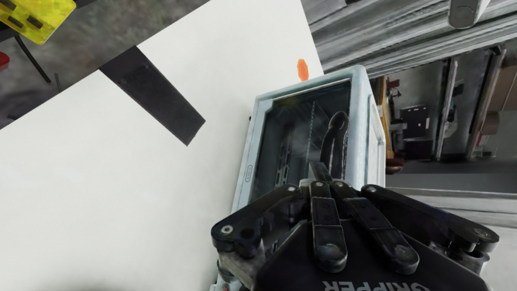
<question>relative position of the surface at 177,179 wrt fingertips in gripper coords</question>
<answer>160 millimetres to the left, 44 millimetres down and 70 millimetres forward.</answer>
<question>how much sideways and how much vertical for the gripper to target the surface at 189,57</question>
<answer>153 millimetres to the left and 100 millimetres up to line up with the surface at 189,57.</answer>
<question>How far would the fingers have to move in a straight line to touch the grey ridged tray seen at 377,146?</question>
<answer>Something like 238 millimetres.</answer>
<question>Relative to the TCP, is the surface at 124,79 off to the right?</question>
<answer>No.</answer>
<question>In the gripper's own coordinates, how far up or down is the surface at 124,79 from its approach axis?</question>
<answer>The surface at 124,79 is 73 millimetres up.</answer>
